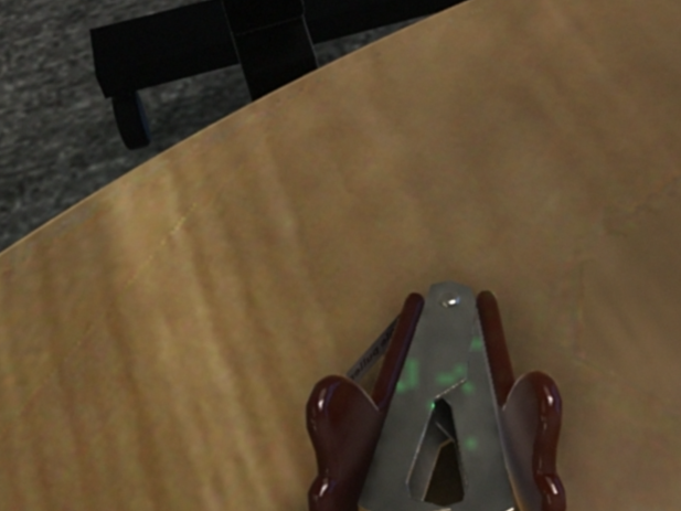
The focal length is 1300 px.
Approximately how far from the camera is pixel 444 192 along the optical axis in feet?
0.819

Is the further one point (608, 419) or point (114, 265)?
point (114, 265)

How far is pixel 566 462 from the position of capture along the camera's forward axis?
8.36 inches

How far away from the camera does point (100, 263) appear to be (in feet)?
0.826

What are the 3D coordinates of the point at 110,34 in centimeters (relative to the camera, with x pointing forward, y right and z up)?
(121.9, -21.5, 20.7)

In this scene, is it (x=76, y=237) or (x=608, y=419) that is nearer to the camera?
(x=608, y=419)

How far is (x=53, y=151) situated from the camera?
1.280m

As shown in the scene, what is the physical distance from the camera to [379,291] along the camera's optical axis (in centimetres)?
23.8

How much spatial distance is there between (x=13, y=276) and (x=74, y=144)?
3.459 feet

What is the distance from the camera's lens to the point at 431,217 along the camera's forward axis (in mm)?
247

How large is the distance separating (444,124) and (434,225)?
0.084 ft

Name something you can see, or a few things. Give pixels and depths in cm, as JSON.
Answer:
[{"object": "staple remover", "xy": [464, 364], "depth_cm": 20.4}]

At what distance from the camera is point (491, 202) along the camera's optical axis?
247 millimetres

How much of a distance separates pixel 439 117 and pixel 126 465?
0.094 m

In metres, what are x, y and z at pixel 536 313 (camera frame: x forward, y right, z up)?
(0.230, 0.035, -0.010)

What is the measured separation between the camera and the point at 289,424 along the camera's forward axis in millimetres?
224

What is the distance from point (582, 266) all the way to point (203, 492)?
7.9cm
